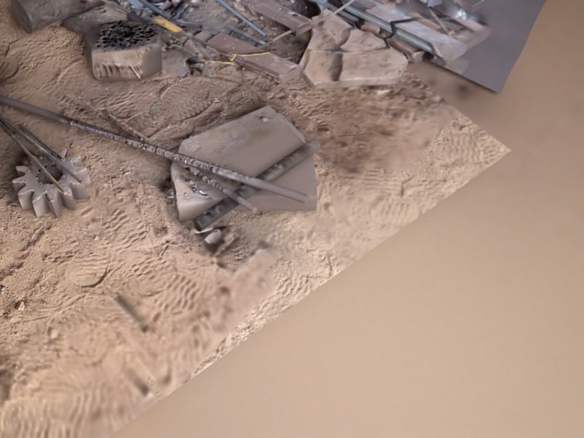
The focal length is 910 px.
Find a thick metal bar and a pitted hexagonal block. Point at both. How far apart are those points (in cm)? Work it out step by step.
Thick metal bar: pixel (311, 145), depth ~ 238.1 cm
Pitted hexagonal block: pixel (119, 41), depth ~ 258.8 cm
Gap in the image plane ~ 62.5 cm
Depth gap = 258.8 - 238.1 = 20.7 cm
Total distance = sqrt(gap in the image plane**2 + depth gap**2) = sqrt(62.5**2 + 20.7**2) = 65.8 cm
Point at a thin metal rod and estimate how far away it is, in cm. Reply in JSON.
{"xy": [80, 180], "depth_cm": 223.7}
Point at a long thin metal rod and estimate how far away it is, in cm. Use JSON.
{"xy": [278, 189], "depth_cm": 221.5}
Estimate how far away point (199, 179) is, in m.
2.326
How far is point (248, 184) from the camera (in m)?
2.253
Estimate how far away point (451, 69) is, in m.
2.624
